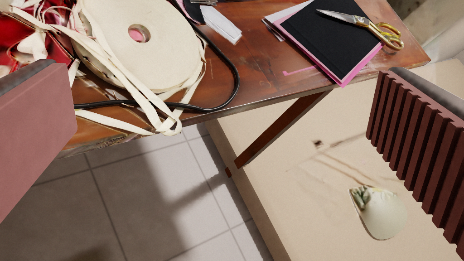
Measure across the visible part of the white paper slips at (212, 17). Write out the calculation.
Actual size ≈ 7.9 cm
Edges: (199, 6), (237, 38)
Size in pixels = √((237 − 199)² + (38 − 6)²) = 50 px
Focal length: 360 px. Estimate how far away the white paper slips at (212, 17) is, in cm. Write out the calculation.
Distance = focal length × actual size / size in pixels = 360 × 7.9 / 50 = 56.9 cm
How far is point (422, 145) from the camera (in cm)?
7.5
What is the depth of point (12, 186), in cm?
7.0
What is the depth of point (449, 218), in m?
0.065
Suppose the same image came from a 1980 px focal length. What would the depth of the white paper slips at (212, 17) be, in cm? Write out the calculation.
Distance = focal length × actual size / size in pixels = 1980 × 7.9 / 50 = 312.8 cm
